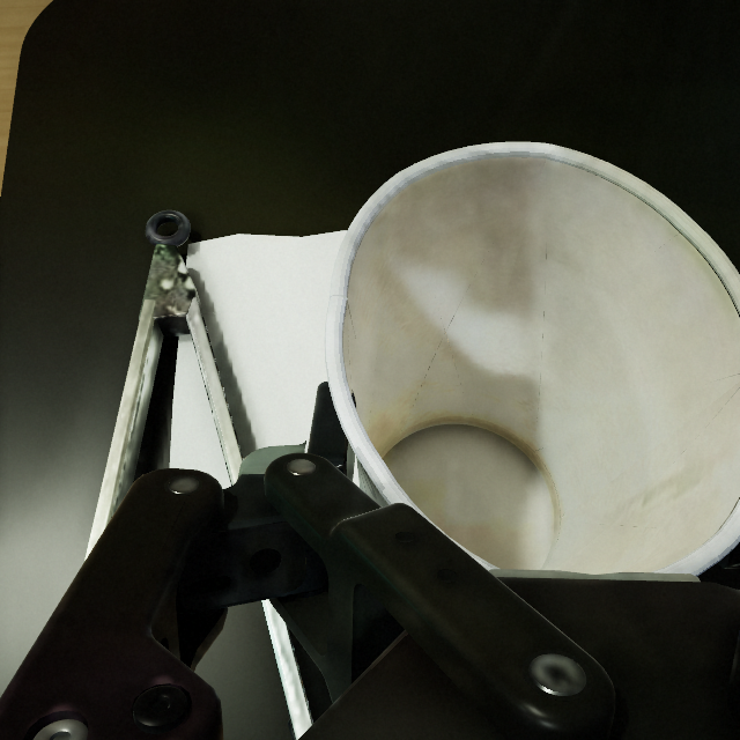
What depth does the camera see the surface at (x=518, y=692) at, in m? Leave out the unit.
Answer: 0.073
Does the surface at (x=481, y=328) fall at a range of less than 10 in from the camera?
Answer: yes
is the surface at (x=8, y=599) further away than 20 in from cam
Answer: no
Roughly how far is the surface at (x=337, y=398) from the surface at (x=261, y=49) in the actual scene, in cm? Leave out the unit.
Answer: 37.0
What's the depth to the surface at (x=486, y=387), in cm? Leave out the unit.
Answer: 22.5
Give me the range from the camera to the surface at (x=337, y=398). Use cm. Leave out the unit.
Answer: 12.6
